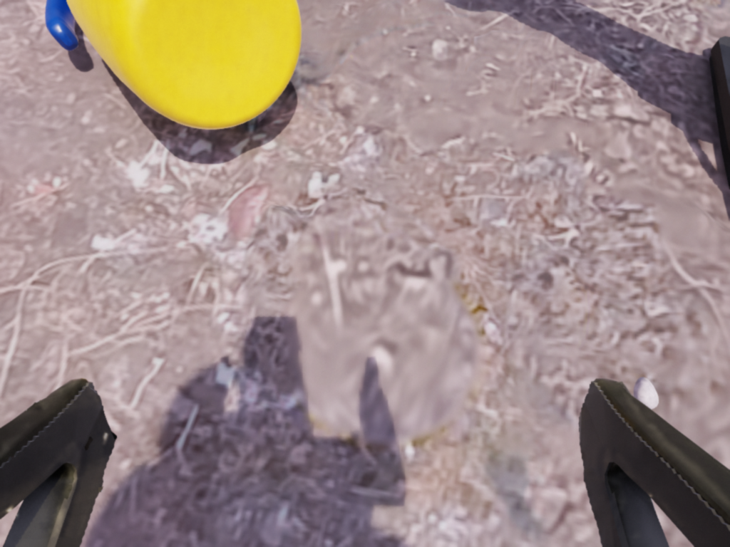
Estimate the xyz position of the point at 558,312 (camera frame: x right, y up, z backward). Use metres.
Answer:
(0.129, -0.026, -0.342)

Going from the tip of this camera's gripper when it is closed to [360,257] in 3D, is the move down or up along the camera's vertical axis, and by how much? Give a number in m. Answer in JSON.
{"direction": "up", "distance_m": 0.036}

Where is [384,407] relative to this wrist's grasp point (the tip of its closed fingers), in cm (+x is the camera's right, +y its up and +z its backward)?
(1.6, -6.0, -22.5)

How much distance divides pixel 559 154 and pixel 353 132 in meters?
0.166

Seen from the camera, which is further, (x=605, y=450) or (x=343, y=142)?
(x=343, y=142)

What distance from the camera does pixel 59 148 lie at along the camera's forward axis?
409 millimetres

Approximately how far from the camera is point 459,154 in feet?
1.362

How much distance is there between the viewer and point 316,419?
32.0 cm

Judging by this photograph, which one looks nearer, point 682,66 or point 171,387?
point 171,387

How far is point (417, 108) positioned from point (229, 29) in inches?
6.63

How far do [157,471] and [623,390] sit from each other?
28.6 cm

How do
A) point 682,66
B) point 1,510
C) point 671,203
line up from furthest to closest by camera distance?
point 682,66
point 671,203
point 1,510

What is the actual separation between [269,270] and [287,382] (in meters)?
0.084

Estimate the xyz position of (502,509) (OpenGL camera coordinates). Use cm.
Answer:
(7.8, -13.4, -29.2)

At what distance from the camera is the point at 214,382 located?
0.331m

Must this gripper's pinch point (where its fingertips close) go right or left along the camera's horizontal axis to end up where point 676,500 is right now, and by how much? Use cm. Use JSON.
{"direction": "right", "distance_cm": 4.6}

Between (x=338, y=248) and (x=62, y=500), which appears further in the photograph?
(x=338, y=248)

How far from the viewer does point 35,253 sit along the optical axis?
1.212 ft

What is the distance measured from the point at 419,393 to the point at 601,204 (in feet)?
0.657

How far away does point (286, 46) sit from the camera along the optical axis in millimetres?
346

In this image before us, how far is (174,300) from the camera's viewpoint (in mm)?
356

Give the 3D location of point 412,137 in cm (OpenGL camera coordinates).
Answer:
(3.9, 11.1, -42.1)

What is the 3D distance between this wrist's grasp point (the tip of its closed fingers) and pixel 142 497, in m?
0.255

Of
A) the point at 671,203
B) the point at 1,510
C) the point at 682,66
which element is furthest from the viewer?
the point at 682,66

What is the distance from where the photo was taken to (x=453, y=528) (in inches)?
11.41

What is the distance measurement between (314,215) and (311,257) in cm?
4.0

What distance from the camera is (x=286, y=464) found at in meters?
0.310
